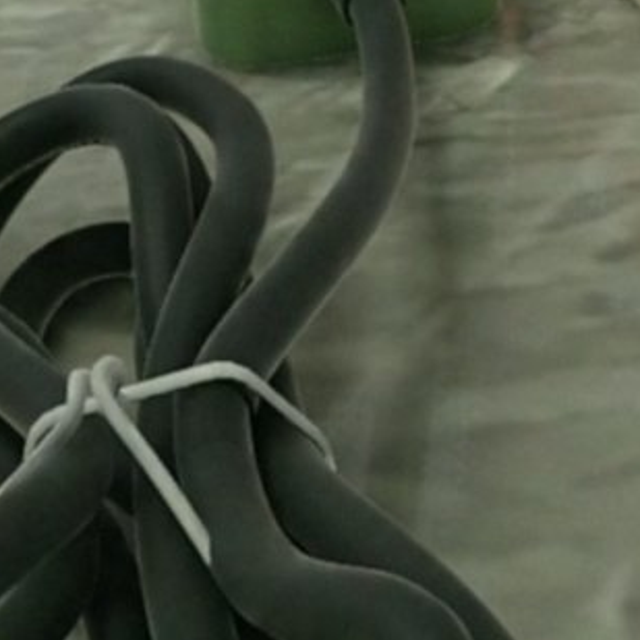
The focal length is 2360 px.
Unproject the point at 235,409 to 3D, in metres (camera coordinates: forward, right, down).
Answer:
(0.220, -0.008, 0.008)

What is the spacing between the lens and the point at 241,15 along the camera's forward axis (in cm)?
34.4

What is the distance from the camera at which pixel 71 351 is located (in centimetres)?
28.8

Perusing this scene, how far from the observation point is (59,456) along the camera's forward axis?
21.0 centimetres

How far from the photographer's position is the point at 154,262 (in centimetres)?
25.0

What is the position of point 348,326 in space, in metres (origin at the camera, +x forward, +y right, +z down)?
(0.287, 0.004, 0.001)

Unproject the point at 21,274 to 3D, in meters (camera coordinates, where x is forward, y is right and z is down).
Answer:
(0.288, -0.036, -0.006)

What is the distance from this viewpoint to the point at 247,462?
0.700ft

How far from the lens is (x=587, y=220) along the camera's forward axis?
0.303 m

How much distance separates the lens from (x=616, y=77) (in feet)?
1.105

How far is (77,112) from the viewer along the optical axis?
0.278 m

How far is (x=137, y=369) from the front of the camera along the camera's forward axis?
0.274 meters
